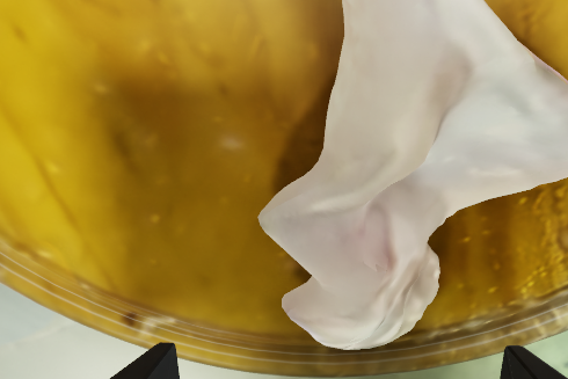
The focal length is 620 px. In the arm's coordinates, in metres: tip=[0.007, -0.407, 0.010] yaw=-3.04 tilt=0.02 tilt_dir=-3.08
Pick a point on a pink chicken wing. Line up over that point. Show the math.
Pink chicken wing: at (454, 103)
Going straight down, the gripper lands at: (335, 276)
Offset right in the image ~ 0.024 m
Offset up in the image ~ 0.040 m
Image right, in the arm's axes = (cos(yaw), sin(yaw)) = (cos(-3.04), sin(-3.04)) = (-0.995, -0.101)
Image up, in the arm's axes = (-sin(yaw), cos(yaw)) = (0.101, -0.995)
Move = offset right * image right + offset up * image up = 0.024 * (-0.995, -0.101) + 0.040 * (0.101, -0.995) = (-0.020, -0.042) m
New position = tip + move = (0.007, -0.407) + (-0.020, -0.042) = (-0.013, -0.449) m
Distance to move = sqrt((-0.020)**2 + (-0.042)**2) = 0.047 m
Lined up to begin with (within 0.02 m)? 0.047 >= 0.02, so no
